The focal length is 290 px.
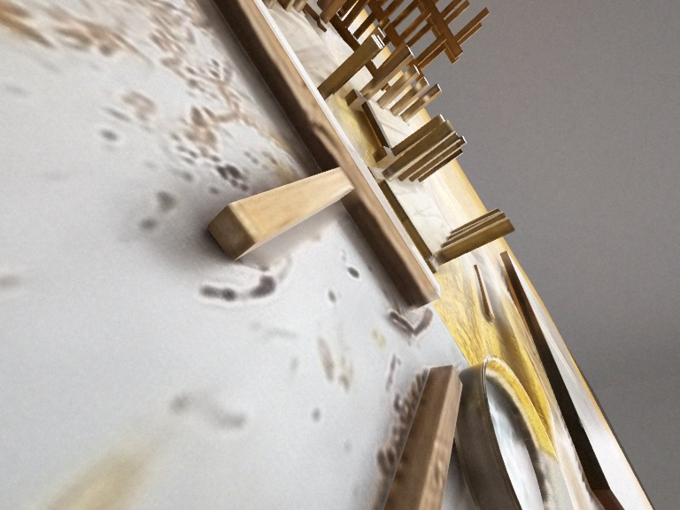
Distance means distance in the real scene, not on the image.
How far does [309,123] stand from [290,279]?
0.081 meters

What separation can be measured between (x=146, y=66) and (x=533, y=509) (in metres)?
0.222

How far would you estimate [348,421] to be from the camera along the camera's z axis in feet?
0.265

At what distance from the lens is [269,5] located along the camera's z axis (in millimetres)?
223

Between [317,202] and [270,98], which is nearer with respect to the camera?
[317,202]

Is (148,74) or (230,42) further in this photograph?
(230,42)

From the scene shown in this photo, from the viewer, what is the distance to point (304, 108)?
13.1 cm

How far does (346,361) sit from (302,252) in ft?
0.127

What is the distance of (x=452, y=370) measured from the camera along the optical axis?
0.117 meters

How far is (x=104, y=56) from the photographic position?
75 mm

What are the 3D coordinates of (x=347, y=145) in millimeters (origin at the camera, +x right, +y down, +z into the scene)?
(4, -51, 134)

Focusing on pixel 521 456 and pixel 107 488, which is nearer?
pixel 107 488

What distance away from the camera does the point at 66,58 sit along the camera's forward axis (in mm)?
67

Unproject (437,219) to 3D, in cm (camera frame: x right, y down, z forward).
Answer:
(10.5, -3.8, 30.6)

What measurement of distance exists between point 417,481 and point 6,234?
10.4cm

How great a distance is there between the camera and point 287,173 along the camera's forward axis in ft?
0.374

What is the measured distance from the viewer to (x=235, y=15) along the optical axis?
13.0 cm

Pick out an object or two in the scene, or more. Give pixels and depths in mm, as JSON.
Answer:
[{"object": "short peg", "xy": [287, 202], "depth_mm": 86}, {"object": "thin stick", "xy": [426, 487], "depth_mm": 76}, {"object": "long stick", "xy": [413, 285], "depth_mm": 136}]
